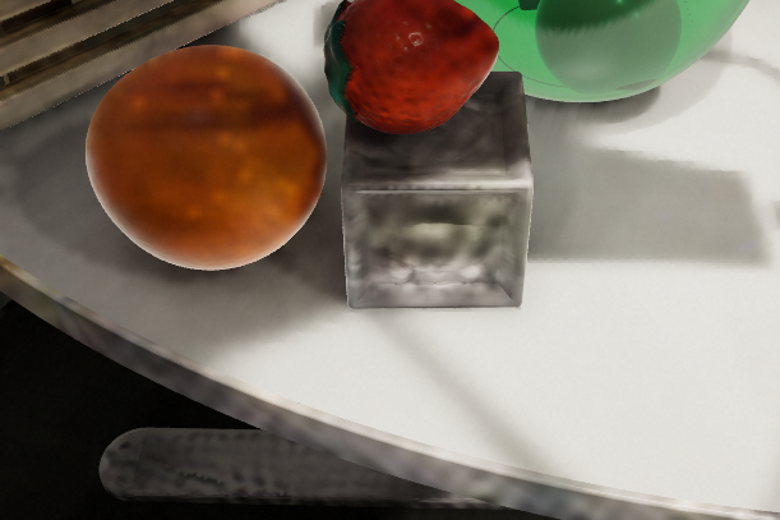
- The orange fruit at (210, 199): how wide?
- 6.8cm
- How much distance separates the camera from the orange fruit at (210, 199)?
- 31.9cm
